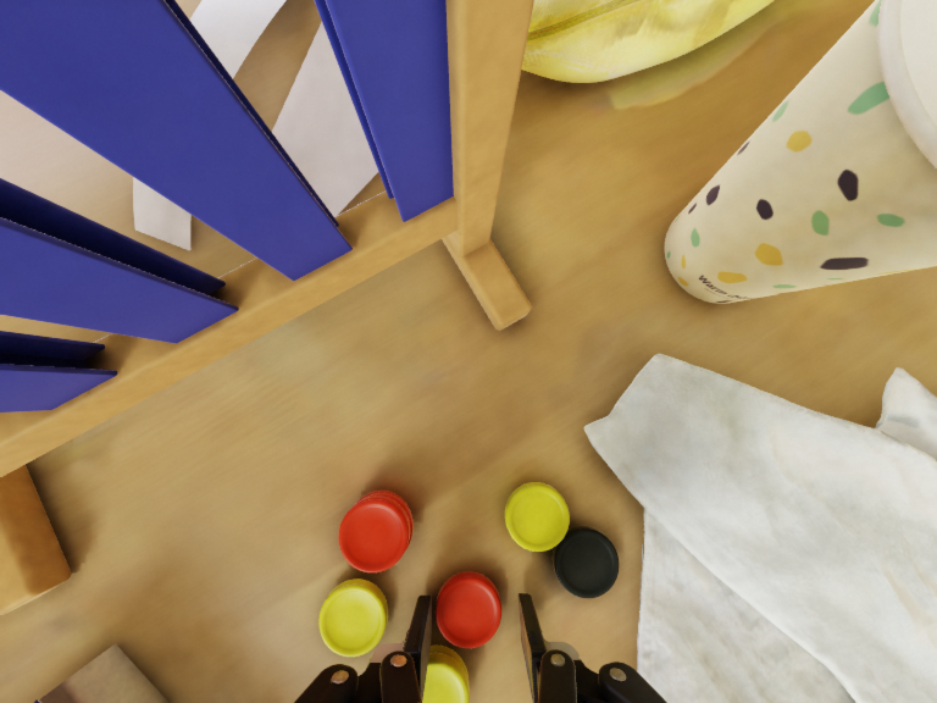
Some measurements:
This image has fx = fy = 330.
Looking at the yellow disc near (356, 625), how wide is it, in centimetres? It's about 3.2 centimetres across.
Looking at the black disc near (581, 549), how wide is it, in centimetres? It's about 3.2 centimetres across.
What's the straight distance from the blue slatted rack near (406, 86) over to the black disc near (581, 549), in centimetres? That's roughly 19.2 centimetres.
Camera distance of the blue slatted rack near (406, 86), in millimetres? Somewhere near 71 millimetres.
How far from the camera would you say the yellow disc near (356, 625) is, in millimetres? 154 millimetres from the camera.
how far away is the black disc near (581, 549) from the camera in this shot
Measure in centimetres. Maybe 16.1 centimetres.
